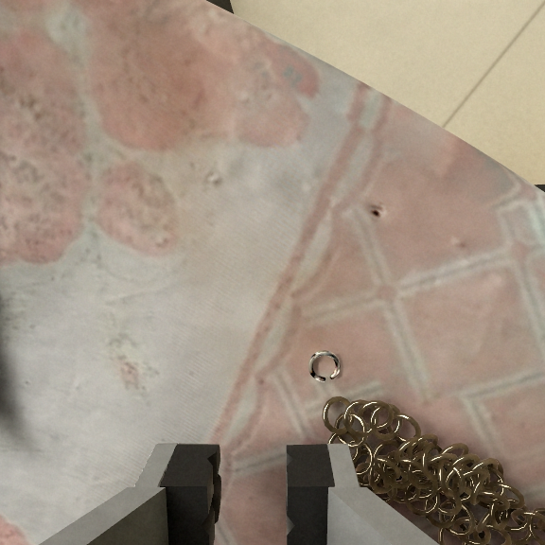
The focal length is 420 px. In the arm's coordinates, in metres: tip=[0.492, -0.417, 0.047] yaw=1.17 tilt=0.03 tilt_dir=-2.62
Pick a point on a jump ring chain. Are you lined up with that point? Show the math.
Jump ring chain: at (457, 466)
Spot straight below the gripper: (259, 427)
Error right in the picture ≈ 0.055 m
Error up in the picture ≈ -0.008 m
Picture right, in the arm's axes = (cos(yaw), sin(yaw)) = (cos(1.17), sin(1.17)) = (0.390, 0.921)
Picture up, in the arm's axes = (-sin(yaw), cos(yaw)) = (-0.921, 0.390)
Move = error right · picture right + error up · picture up = 0.055 · (0.390, 0.921) + (-0.008) · (-0.921, 0.390) = (0.029, 0.048) m
New position = tip + move = (0.492, -0.417) + (0.029, 0.048) = (0.521, -0.369) m
Length of the move = √(0.029² + 0.048²) = 0.056 m
Lined up (within 0.02 m)? 0.056 ≥ 0.02, so no
